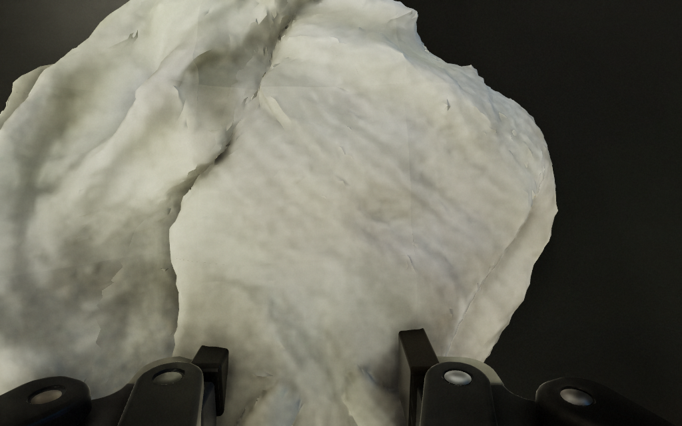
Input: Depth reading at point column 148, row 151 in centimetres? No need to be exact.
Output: Around 10 centimetres.
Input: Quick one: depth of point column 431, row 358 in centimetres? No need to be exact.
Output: Around 9 centimetres.
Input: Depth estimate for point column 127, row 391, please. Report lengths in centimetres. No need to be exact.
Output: Around 8 centimetres.
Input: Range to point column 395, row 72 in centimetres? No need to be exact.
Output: Around 11 centimetres.
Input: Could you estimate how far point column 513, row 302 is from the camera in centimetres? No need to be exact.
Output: Around 13 centimetres.
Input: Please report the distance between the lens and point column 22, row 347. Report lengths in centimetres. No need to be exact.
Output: Around 9 centimetres.
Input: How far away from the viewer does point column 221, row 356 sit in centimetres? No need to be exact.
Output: Around 9 centimetres.
